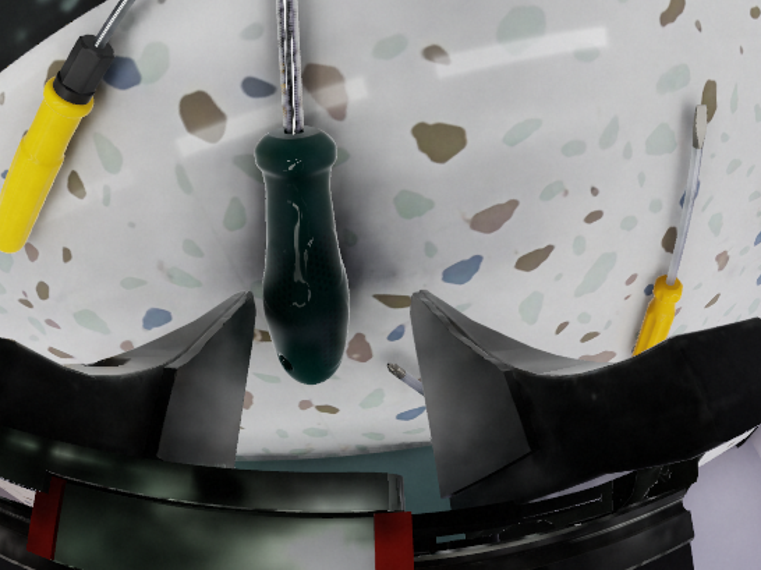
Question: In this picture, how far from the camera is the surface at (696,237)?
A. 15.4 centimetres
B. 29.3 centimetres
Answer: A

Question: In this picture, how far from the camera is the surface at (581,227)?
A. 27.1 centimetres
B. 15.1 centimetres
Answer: B

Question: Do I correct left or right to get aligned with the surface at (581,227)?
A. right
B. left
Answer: A

